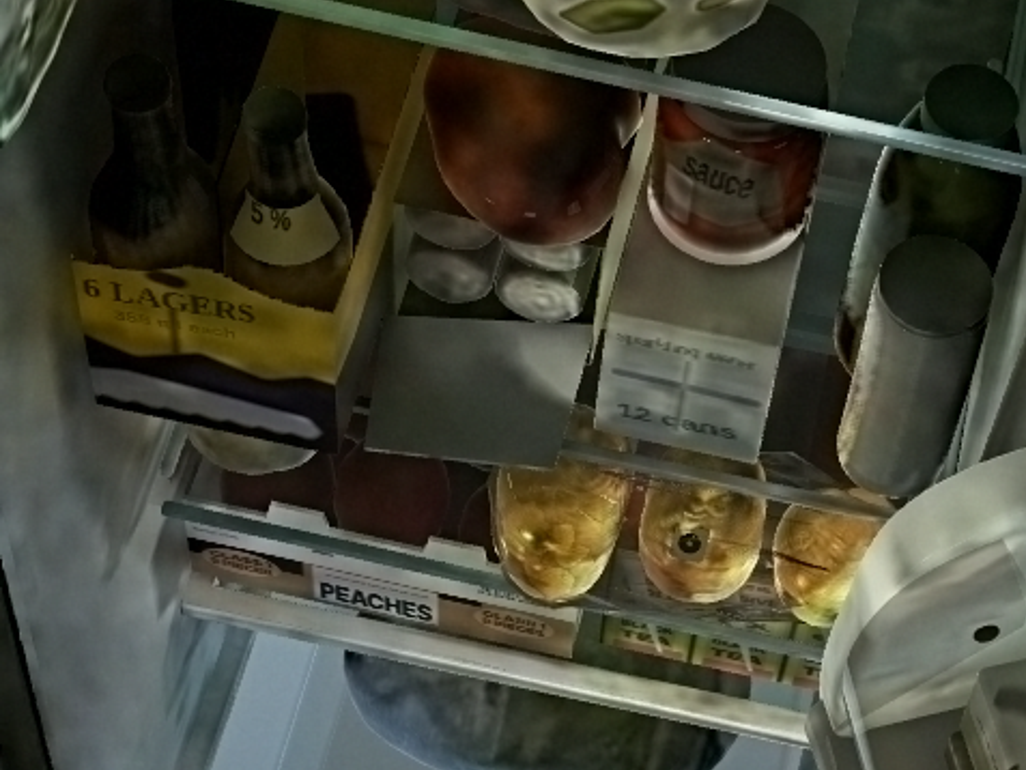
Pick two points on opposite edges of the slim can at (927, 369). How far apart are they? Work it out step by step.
Real size ≈ 5.4 cm
Edges: (858, 352), (969, 380)
Size in the image = sqrt((969 - 858)^2 + (380 - 352)^2) = 114 px
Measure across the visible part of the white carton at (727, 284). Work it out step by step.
Real size ≈ 8.2 cm
Edges: (622, 261), (791, 298)
Size in the image = sqrt((791 - 622)^2 + (298 - 261)^2) = 173 px
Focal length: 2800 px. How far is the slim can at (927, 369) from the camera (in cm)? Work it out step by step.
Depth = focal length * real size / size in the image = 2800 * 5.4 / 114 = 132.6 cm
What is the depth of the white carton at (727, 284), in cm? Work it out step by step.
Depth = focal length * real size / size in the image = 2800 * 8.2 / 173 = 132.7 cm
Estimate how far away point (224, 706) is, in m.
1.831
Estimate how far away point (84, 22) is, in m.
1.207
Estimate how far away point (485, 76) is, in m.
1.312
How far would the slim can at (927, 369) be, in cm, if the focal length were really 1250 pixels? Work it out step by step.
Depth = focal length * real size / size in the image = 1250 * 5.4 / 114 = 59.2 cm
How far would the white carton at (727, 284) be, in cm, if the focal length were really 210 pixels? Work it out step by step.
Depth = focal length * real size / size in the image = 210 * 8.2 / 173 = 10.0 cm
